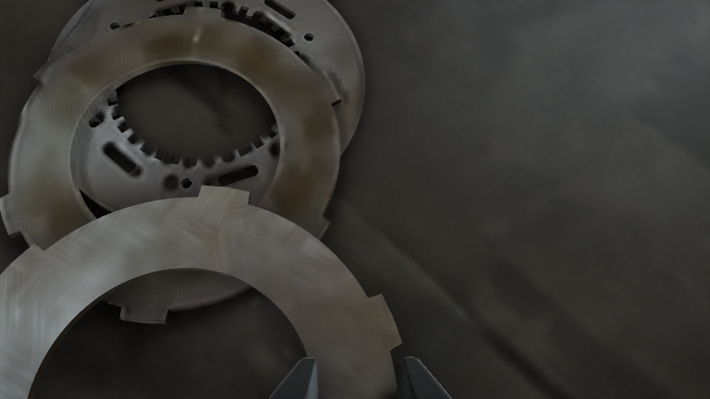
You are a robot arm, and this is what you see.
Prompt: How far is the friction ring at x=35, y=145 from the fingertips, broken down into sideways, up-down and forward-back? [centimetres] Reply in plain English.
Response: The TCP reaches the friction ring at x=35, y=145 after a tool-frame translation of 9.5 centimetres left, 3.4 centimetres up and 5.9 centimetres forward.

